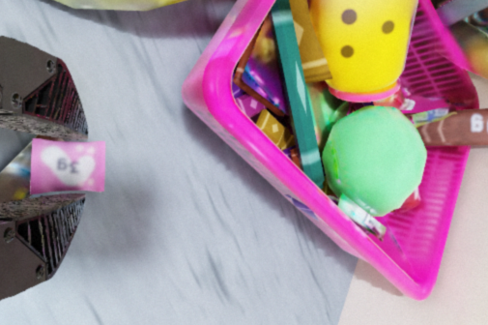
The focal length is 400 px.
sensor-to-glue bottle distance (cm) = 36
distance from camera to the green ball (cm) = 31
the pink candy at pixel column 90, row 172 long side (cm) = 3
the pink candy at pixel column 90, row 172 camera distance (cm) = 20
